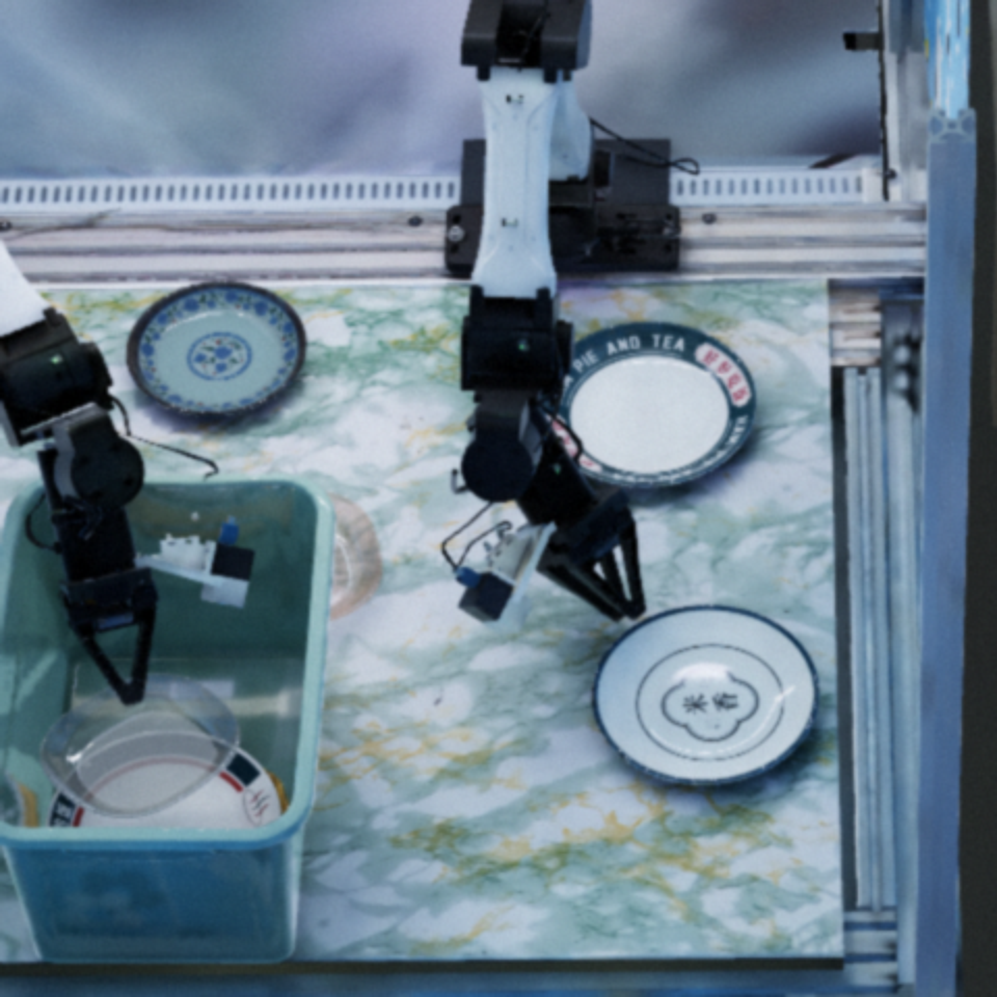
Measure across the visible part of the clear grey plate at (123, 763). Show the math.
Real size ≈ 13.9 cm
Edges: (66, 795), (216, 695)
Apparent size = √((216 − 66)² + (795 − 695)²) = 180 px
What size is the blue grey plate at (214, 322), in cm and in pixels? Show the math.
Real size ≈ 15.1 cm
Edges: (127, 347), (306, 347)
Apparent size = 306 − 127 = 179 px
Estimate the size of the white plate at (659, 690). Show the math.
Real size ≈ 18.1 cm
Edges: (592, 694), (820, 694)
Apparent size = 820 − 592 = 228 px
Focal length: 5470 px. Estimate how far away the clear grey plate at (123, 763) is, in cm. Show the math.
Distance from the camera = focal length × real size ÷ apparent size = 5470 × 13.9 ÷ 180 = 422.4 cm
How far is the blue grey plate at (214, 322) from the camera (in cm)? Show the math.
Distance from the camera = focal length × real size ÷ apparent size = 5470 × 15.1 ÷ 179 = 461.4 cm
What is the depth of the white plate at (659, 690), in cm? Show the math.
Distance from the camera = focal length × real size ÷ apparent size = 5470 × 18.1 ÷ 228 = 434.2 cm
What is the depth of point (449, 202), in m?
4.706
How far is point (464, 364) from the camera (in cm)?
428.4
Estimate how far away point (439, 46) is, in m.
4.830
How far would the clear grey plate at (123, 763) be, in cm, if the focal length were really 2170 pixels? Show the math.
Distance from the camera = focal length × real size ÷ apparent size = 2170 × 13.9 ÷ 180 = 167.6 cm
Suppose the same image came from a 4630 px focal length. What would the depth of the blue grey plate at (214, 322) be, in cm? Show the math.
Distance from the camera = focal length × real size ÷ apparent size = 4630 × 15.1 ÷ 179 = 390.6 cm
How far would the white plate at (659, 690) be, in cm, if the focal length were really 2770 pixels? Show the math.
Distance from the camera = focal length × real size ÷ apparent size = 2770 × 18.1 ÷ 228 = 219.9 cm
